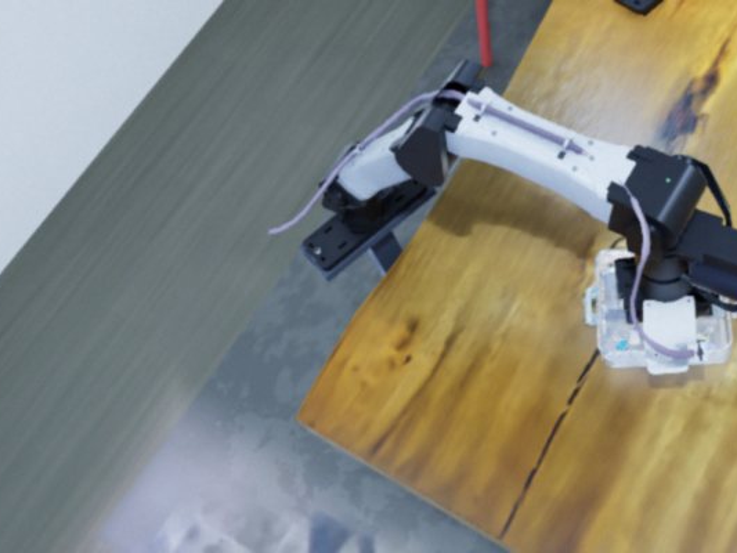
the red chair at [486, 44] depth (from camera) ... 230.7 centimetres
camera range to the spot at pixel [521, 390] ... 107.2 centimetres
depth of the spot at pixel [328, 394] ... 115.8 centimetres
